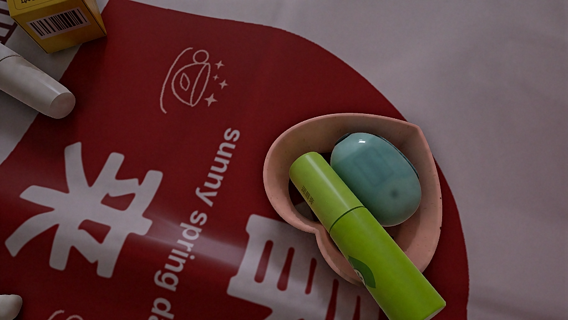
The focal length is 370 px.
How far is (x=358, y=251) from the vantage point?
4.89 inches

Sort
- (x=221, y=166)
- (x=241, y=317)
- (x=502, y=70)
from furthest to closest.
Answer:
1. (x=502, y=70)
2. (x=221, y=166)
3. (x=241, y=317)

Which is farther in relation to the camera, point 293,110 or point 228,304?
point 293,110

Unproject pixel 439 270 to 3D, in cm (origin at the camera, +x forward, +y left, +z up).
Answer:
(15.2, -6.4, -4.6)

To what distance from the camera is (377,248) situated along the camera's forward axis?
0.122 m

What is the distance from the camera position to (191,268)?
5.61 inches

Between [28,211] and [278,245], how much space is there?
0.337 ft

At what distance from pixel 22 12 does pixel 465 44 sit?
0.210 m

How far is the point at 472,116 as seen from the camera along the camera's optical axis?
6.91 inches

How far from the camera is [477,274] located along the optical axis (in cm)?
15.1

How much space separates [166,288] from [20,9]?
13.5cm

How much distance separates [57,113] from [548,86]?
0.767 ft

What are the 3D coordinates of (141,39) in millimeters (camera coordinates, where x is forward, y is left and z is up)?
(189, 73, 62)

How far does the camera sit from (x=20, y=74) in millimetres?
161

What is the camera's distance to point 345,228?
0.423 feet

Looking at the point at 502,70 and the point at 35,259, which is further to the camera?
the point at 502,70

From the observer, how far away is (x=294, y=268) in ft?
0.485
